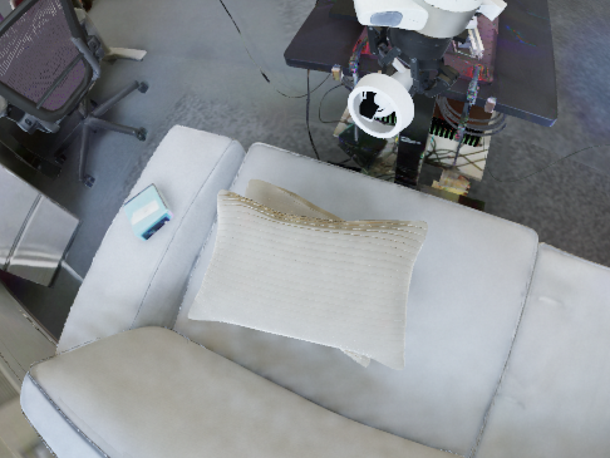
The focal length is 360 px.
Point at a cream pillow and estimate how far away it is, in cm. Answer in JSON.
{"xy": [251, 274], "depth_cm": 61.3}
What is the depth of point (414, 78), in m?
0.45
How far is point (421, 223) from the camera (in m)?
0.67
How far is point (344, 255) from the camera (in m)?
0.61
